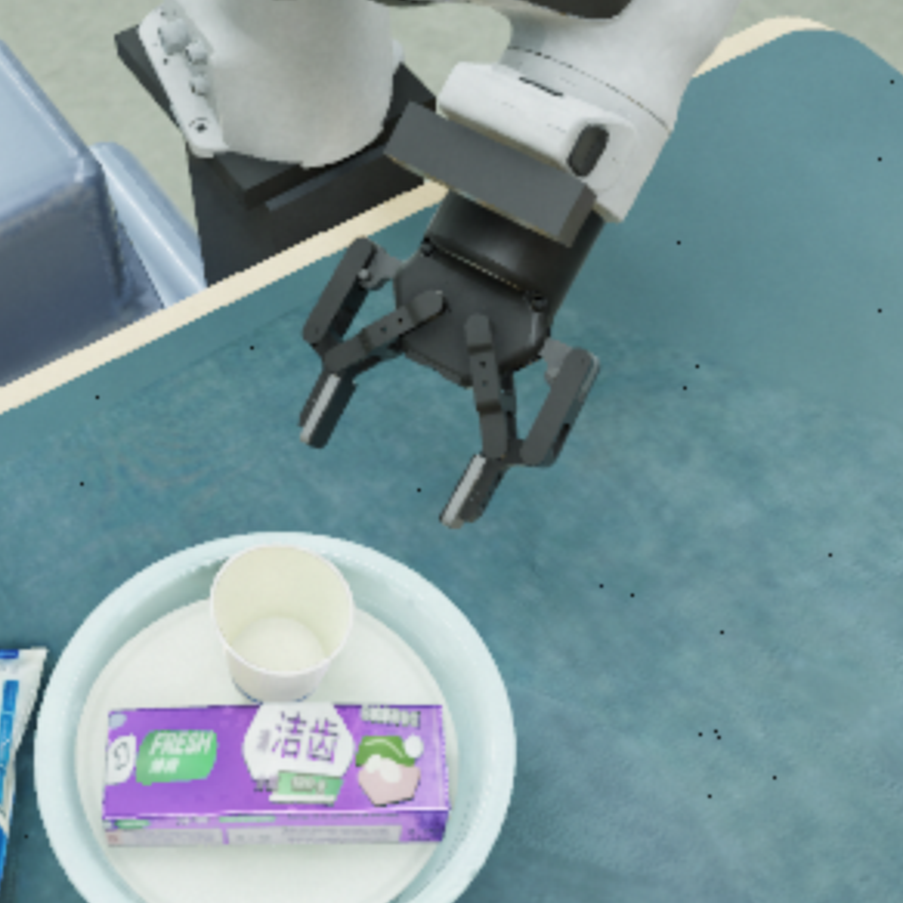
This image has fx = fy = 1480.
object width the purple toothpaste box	7 cm
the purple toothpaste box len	17 cm
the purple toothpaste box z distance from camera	75 cm
